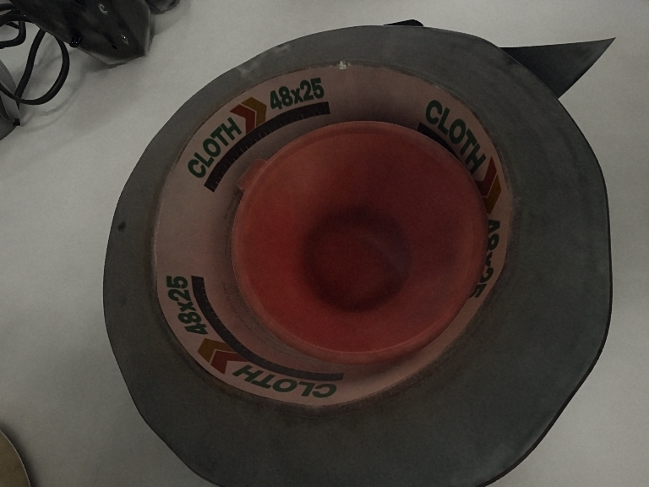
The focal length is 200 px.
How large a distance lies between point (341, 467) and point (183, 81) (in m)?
0.221

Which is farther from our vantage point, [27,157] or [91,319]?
[27,157]

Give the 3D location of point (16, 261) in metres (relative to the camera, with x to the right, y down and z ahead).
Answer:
(-0.201, 0.012, 0.129)

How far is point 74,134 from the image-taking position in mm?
156

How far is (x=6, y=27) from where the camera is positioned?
10.17 inches

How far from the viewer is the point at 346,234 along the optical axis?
0.287ft

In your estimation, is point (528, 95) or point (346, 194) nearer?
point (528, 95)

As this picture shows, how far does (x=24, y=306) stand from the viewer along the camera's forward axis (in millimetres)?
116

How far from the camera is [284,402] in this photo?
3.2 centimetres

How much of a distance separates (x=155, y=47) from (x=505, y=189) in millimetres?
271

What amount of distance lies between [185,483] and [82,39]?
11.34 inches

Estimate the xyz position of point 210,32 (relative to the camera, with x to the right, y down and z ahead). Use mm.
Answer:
(-91, -169, 158)

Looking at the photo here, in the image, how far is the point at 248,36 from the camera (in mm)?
146

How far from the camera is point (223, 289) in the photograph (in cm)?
6.4

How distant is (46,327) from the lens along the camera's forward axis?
0.357ft

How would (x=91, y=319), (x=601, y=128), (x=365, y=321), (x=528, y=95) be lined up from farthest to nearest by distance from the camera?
(x=91, y=319)
(x=601, y=128)
(x=365, y=321)
(x=528, y=95)

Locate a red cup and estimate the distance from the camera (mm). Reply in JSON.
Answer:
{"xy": [380, 265], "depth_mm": 81}

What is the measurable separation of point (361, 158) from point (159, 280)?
63mm
